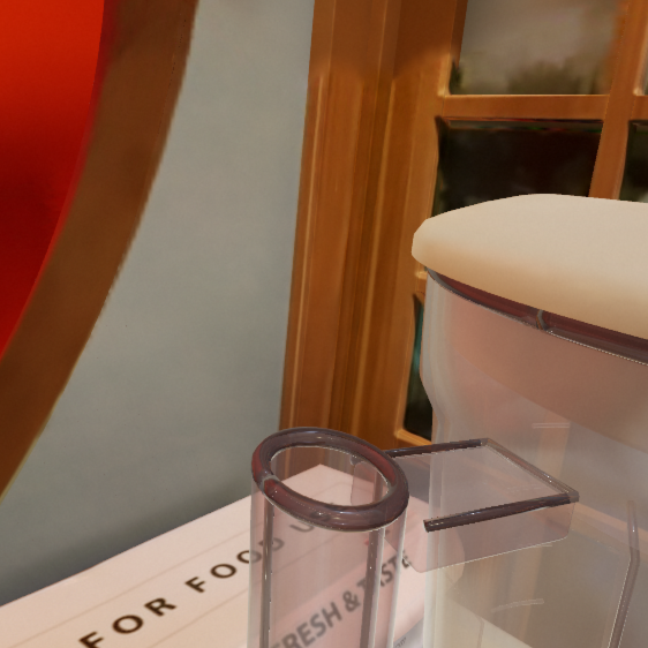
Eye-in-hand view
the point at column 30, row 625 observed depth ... 36.7 cm
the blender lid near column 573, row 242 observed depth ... 6.9 cm
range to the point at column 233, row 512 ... 50.6 cm
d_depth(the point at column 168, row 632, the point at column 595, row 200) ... 27.8 cm
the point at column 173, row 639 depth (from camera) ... 35.7 cm
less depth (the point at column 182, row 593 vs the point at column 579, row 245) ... the point at column 579, row 245
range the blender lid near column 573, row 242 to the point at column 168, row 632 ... 36.8 cm
